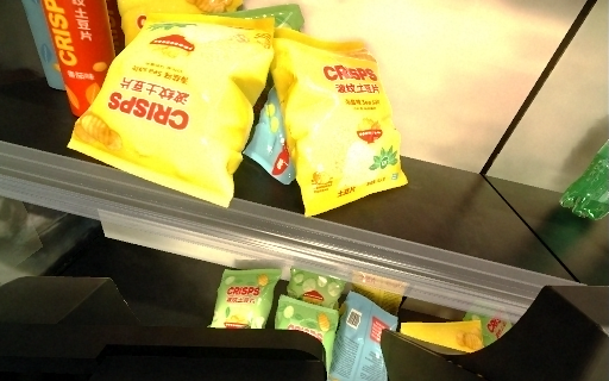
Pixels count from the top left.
The nearer to the camera, of the large yellow chip bag at (345, 150) and the point at (96, 336), is the point at (96, 336).
The z-distance from the camera to the point at (582, 147) is 467 millimetres.
From the lens, the point at (541, 85) is about 430 millimetres away.
The camera depth at the point at (525, 229) is 375 millimetres.
Along the camera's viewing axis, the point at (76, 47) is 347 millimetres out.
Seen from the camera, the point at (356, 63) lies at a depth of 353 millimetres.
